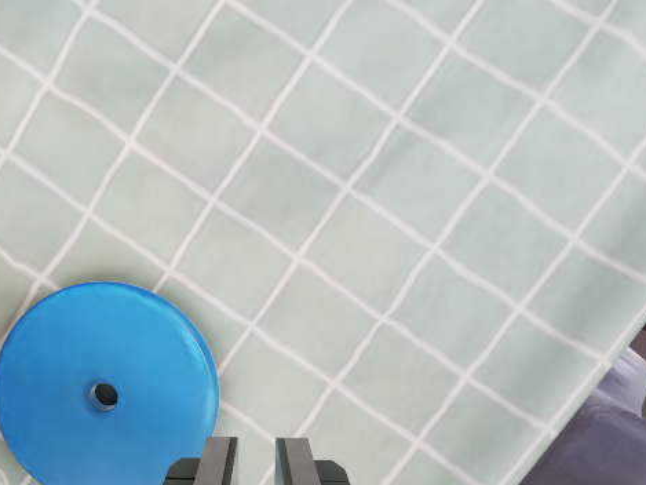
From where the picture was taken, the spot at pixel 248,299 is about 13in away.
Measured point to point, the spot at pixel 412,181 and the blue round disc at 81,465 are 8in apart.
The distance from the camera to the blue round disc at 81,465 is 13in.
